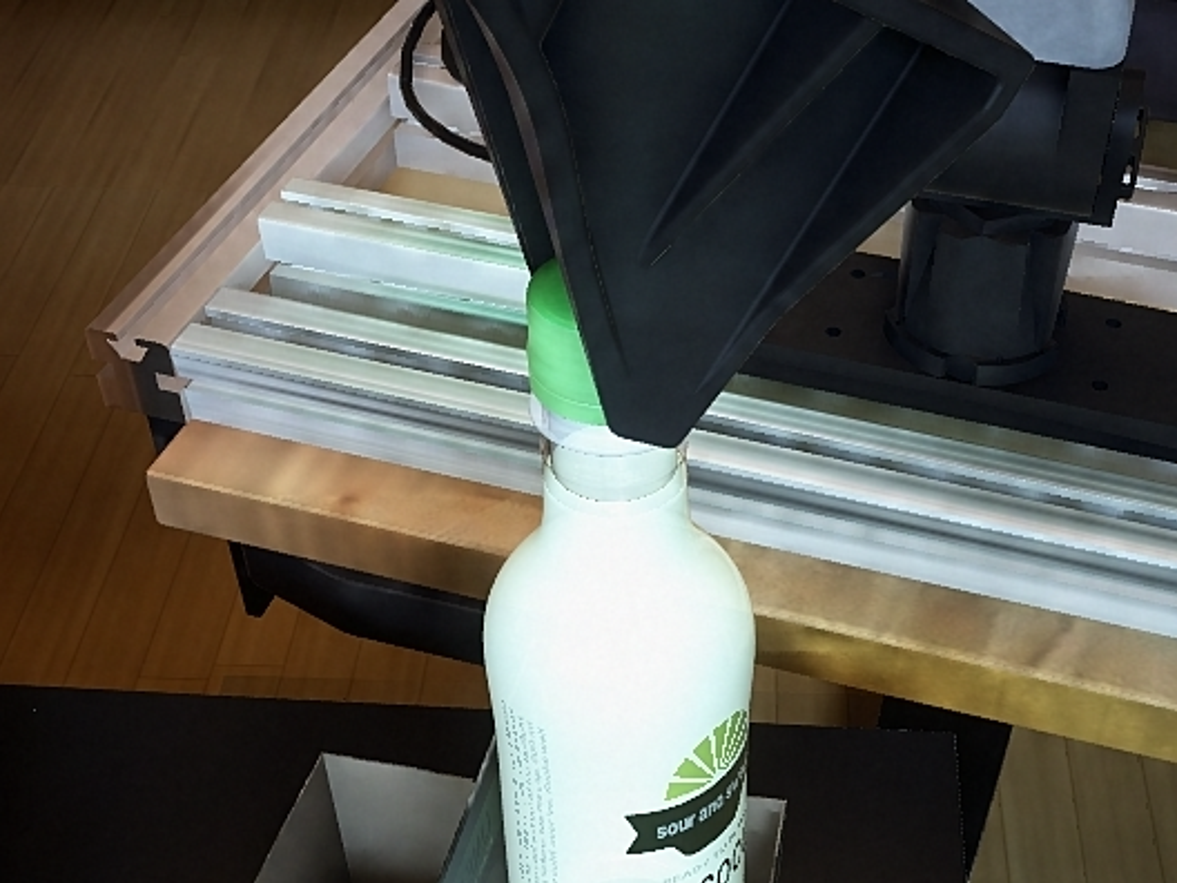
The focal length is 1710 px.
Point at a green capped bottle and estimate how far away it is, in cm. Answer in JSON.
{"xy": [631, 609], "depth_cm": 27.7}
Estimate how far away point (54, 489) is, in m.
1.702
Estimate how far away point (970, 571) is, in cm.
62.2
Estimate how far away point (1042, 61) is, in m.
0.528
